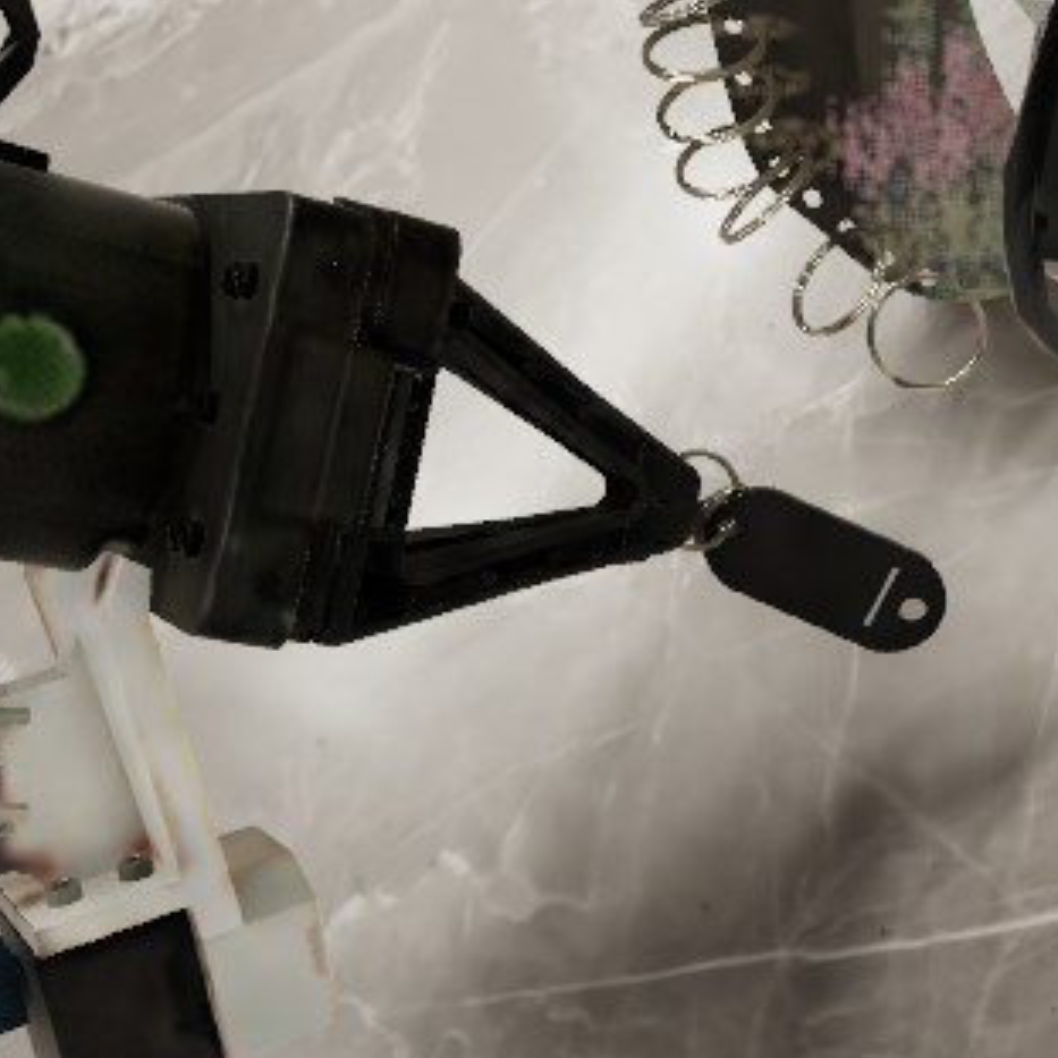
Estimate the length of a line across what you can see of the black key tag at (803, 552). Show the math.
Real span ~ 2.2 cm
Opposite edges: (777, 608), (824, 510)
Apparent span = sqrt((824 - 777)**2 + (608 - 510)**2) = 109 px
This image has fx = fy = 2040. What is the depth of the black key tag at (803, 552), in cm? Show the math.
Depth = focal length * real span / apparent span = 2040 * 2.2 / 109 = 41.2 cm
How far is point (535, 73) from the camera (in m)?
0.495
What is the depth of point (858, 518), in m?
0.445
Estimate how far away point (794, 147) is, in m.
0.409
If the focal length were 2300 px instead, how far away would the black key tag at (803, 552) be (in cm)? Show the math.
Depth = focal length * real span / apparent span = 2300 * 2.2 / 109 = 46.4 cm
